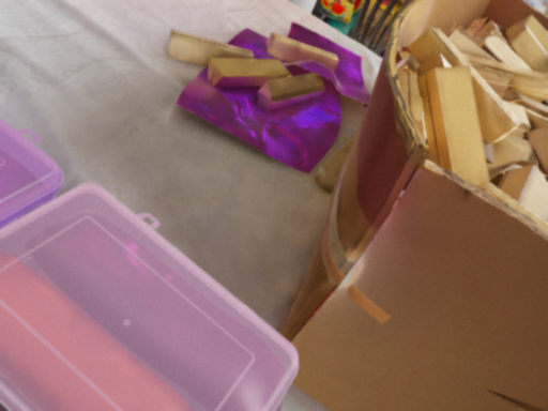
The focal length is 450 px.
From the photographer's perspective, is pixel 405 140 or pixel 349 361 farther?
pixel 349 361

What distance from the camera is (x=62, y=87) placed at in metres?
0.396

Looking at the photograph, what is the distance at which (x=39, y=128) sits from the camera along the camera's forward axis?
0.356 meters

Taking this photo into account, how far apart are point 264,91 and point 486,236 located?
1.088 feet

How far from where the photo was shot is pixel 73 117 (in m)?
0.378

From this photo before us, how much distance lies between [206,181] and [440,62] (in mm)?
206

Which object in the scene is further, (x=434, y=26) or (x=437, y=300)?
(x=434, y=26)

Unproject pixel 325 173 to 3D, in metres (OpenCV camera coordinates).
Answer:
(0.050, -0.030, 0.430)

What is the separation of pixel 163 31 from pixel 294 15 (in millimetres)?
254

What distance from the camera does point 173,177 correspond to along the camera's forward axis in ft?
1.238

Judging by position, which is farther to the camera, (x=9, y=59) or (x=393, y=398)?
(x=9, y=59)

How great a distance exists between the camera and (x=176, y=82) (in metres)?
0.465

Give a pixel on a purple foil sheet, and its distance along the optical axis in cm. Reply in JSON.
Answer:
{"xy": [302, 147], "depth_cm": 47.2}

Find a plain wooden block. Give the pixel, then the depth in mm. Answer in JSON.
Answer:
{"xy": [191, 48], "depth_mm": 491}

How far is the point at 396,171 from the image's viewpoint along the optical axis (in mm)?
209

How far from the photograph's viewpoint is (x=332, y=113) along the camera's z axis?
52.8cm

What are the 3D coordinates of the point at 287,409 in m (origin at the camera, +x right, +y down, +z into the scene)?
(0.009, 0.130, 0.286)

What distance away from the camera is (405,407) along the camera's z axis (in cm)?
26.7

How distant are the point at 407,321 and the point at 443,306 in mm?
24
